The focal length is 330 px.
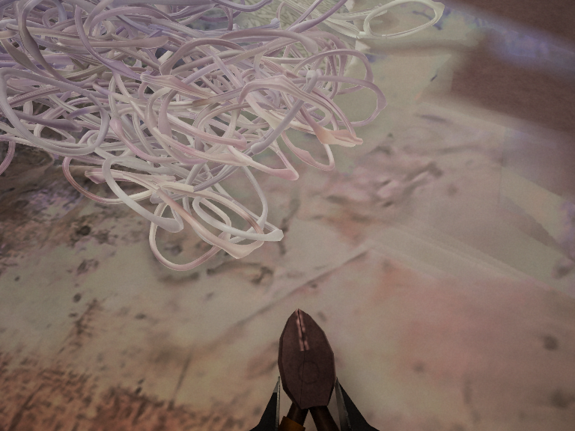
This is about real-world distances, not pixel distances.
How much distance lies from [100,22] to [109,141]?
84 mm

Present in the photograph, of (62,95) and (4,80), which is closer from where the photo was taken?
(4,80)

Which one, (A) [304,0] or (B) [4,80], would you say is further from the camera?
(A) [304,0]

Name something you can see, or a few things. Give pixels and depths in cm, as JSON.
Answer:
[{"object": "black handled pliers", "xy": [310, 383], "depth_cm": 12.5}]

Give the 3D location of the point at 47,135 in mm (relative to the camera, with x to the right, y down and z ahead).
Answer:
(-195, -65, 266)

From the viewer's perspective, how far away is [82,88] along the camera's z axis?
22.0 centimetres

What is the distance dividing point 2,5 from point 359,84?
224 millimetres

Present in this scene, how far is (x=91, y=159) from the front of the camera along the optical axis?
8.91 inches

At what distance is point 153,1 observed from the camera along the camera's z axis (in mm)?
196

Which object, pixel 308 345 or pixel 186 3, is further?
pixel 186 3

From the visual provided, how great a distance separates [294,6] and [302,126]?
0.612 feet

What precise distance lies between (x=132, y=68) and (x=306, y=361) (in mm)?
219

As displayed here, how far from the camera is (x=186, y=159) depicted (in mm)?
207

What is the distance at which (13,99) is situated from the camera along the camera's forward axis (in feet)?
0.664

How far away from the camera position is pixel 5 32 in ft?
0.636

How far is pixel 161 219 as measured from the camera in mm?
171

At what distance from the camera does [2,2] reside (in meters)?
0.198

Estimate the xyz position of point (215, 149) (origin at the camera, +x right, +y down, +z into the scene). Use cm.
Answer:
(-5.0, -4.6, 22.7)
